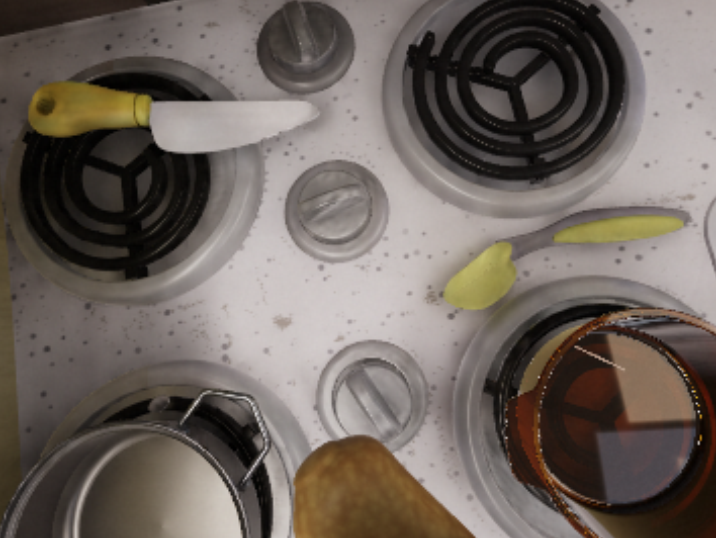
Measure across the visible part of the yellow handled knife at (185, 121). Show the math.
Physical span ≈ 12.3 cm
Edges: (28, 108), (289, 131)
Span in pixels = sqrt((289 - 28)^2 + (131 - 108)^2) = 262 px
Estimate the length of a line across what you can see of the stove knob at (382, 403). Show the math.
Physical span ≈ 3.6 cm
Edges: (335, 392), (412, 410)
Span in pixels = sqrt((412 - 335)^2 + (410 - 392)^2) = 79 px
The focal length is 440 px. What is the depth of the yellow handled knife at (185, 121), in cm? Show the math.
Depth = focal length * physical span / span in pixels = 440 * 12.3 / 262 = 20.7 cm
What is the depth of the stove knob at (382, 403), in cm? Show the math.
Depth = focal length * physical span / span in pixels = 440 * 3.6 / 79 = 20.1 cm
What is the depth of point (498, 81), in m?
0.22
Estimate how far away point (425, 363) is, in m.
0.21
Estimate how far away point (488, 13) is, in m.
0.22
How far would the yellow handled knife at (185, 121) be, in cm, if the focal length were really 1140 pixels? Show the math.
Depth = focal length * physical span / span in pixels = 1140 * 12.3 / 262 = 53.5 cm
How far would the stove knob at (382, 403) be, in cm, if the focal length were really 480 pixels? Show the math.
Depth = focal length * physical span / span in pixels = 480 * 3.6 / 79 = 21.9 cm
